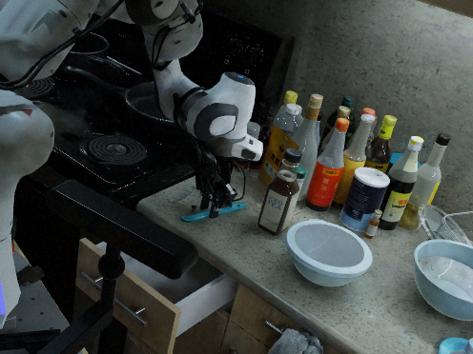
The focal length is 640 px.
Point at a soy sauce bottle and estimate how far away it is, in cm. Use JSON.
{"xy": [391, 206], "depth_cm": 158.6}
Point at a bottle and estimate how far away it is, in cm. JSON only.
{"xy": [333, 167], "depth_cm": 158.1}
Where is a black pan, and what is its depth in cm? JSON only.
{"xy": [135, 118], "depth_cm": 171.9}
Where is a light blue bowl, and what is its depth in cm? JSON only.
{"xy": [459, 252], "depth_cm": 145.3}
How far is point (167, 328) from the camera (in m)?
1.345
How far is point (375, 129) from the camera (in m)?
1.729
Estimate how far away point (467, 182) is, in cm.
160.6
